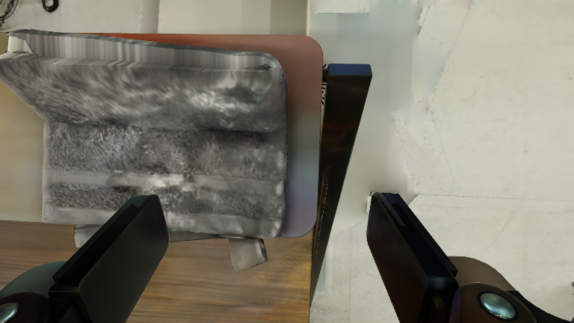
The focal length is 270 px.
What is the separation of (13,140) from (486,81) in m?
1.257

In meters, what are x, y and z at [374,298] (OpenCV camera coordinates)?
(0.326, 0.509, 0.994)

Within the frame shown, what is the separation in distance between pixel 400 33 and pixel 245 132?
3.468 ft

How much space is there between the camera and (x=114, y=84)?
0.504 ft

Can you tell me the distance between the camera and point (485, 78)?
987 mm

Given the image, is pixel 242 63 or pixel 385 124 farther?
pixel 385 124

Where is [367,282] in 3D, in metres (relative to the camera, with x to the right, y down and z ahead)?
(0.299, 0.449, 0.997)

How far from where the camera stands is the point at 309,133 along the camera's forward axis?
0.627ft

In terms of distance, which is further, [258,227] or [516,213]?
[516,213]

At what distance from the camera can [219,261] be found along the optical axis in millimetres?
322

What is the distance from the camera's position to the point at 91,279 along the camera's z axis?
5.7cm

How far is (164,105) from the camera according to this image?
16.3 centimetres

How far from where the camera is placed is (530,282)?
0.959 m

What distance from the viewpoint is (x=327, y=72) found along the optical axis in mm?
193

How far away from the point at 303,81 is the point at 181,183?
0.366ft

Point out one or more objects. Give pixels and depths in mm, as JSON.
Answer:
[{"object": "grey towel", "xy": [236, 172], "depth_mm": 179}]

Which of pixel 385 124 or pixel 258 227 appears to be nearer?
pixel 258 227

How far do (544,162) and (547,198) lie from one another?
0.129 metres
